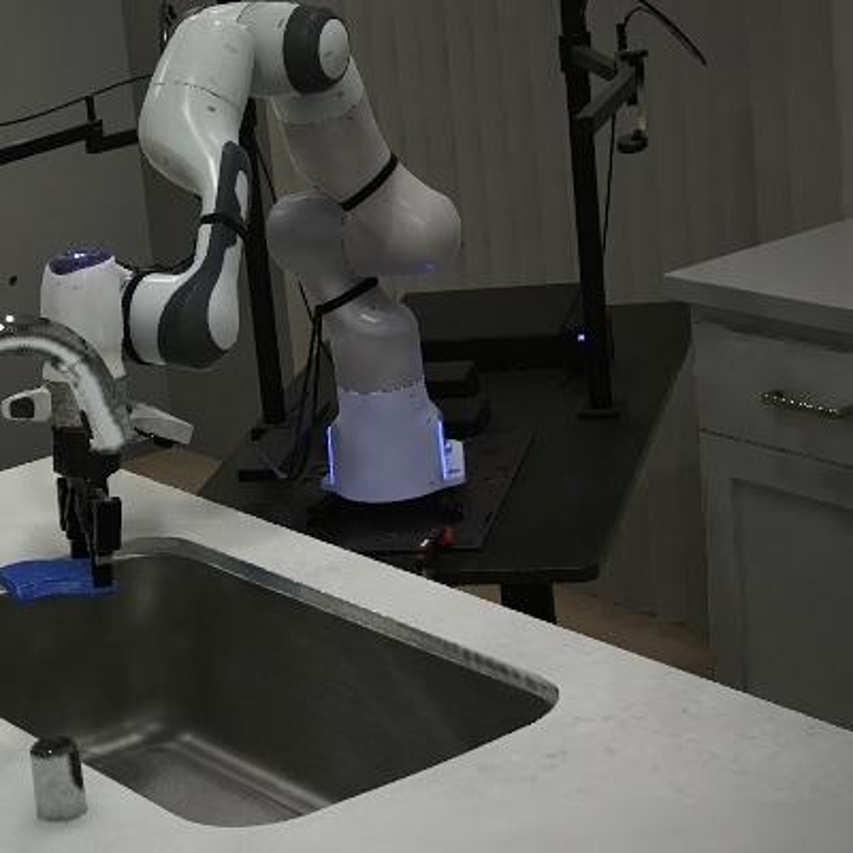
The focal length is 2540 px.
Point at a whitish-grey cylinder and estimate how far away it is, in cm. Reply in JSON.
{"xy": [54, 792], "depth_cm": 220.0}
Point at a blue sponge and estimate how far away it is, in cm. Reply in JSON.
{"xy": [75, 576], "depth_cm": 270.2}
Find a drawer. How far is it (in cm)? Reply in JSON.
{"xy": [747, 393], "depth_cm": 371.8}
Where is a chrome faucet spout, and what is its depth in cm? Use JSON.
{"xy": [30, 335], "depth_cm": 234.7}
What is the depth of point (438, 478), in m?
3.21
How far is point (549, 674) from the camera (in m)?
2.40
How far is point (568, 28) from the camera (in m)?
3.41
